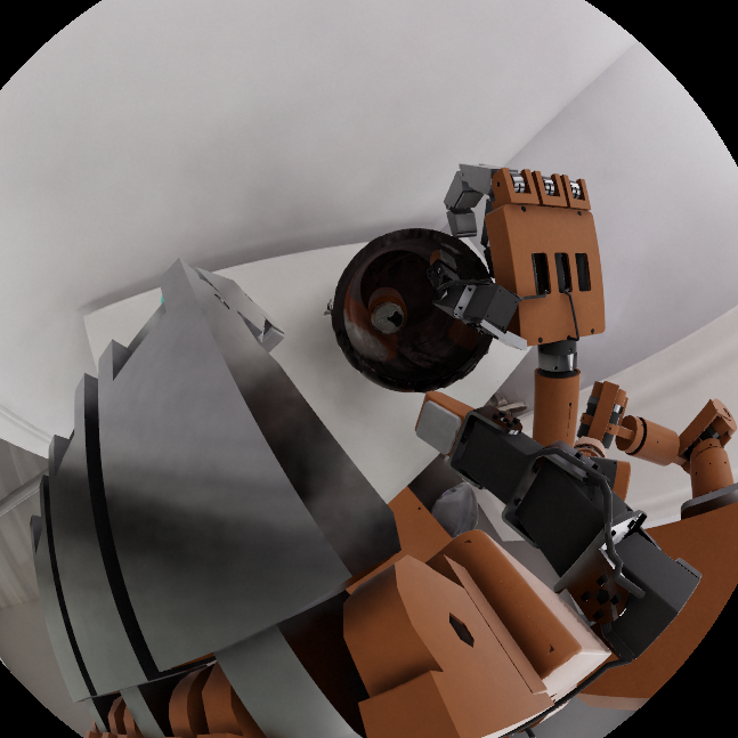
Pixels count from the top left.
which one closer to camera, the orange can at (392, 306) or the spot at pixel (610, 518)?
The spot at pixel (610, 518)
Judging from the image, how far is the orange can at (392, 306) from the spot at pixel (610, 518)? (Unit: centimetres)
Around 43.6 centimetres
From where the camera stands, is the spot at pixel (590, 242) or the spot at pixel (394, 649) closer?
The spot at pixel (394, 649)
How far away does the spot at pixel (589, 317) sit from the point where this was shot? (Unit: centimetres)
Around 24.6 centimetres
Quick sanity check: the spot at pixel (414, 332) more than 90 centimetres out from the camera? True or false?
False
